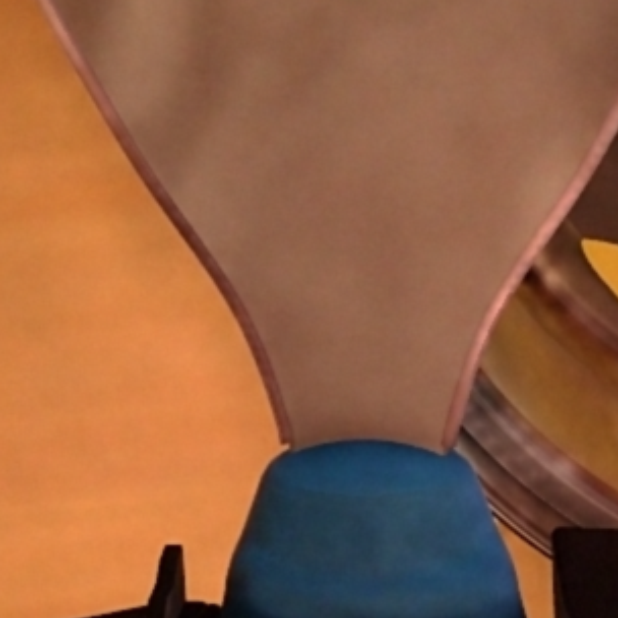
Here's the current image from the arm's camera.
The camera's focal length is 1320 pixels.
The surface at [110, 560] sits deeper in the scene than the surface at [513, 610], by 3 inches.
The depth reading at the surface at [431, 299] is 3 inches.
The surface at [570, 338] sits 5 inches from the camera.
